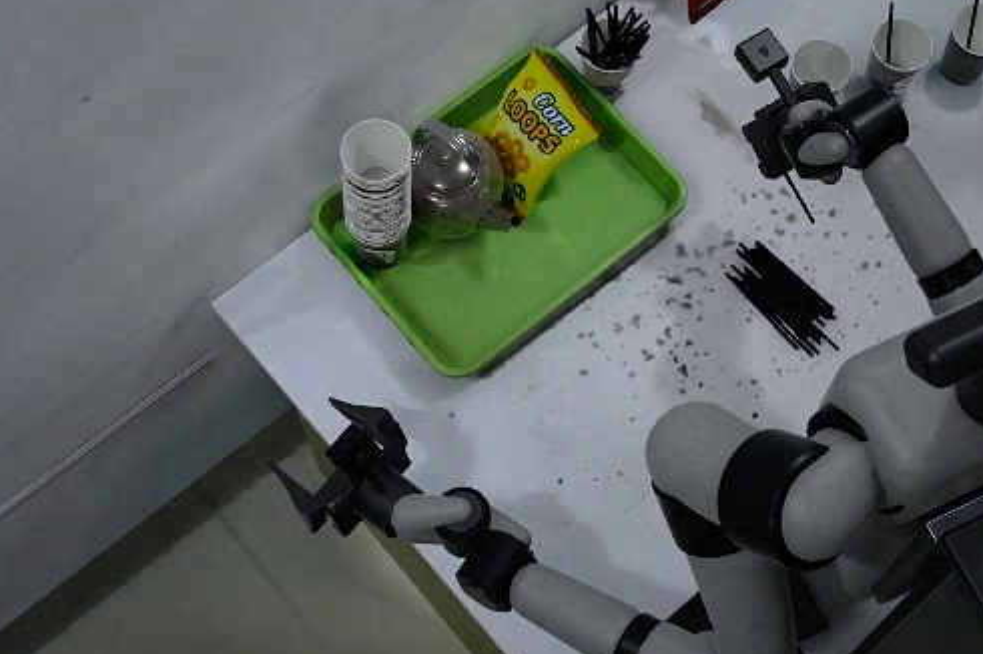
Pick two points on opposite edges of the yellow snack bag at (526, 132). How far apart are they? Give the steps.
Actual size ≈ 10.2 cm
Opposite edges: (497, 106), (561, 163)
Size in pixels = √((561 − 497)² + (163 − 106)²) = 86 px
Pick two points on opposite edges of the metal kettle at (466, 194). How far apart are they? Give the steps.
Actual size ≈ 11.7 cm
Opposite edges: (466, 130), (466, 234)
Size in pixels = 234 − 130 = 104 px
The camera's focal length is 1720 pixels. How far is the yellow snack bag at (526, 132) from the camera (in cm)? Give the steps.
Depth = focal length × actual size / size in pixels = 1720 × 10.2 / 86 = 204.0 cm
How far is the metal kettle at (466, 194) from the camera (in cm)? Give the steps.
Depth = focal length × actual size / size in pixels = 1720 × 11.7 / 104 = 193.5 cm
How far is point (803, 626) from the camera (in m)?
2.31
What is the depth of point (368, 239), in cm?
186.3
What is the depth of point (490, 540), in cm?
163.4
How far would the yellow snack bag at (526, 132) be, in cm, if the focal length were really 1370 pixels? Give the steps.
Depth = focal length × actual size / size in pixels = 1370 × 10.2 / 86 = 162.5 cm
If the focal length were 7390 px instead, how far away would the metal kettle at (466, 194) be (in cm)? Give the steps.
Depth = focal length × actual size / size in pixels = 7390 × 11.7 / 104 = 831.4 cm
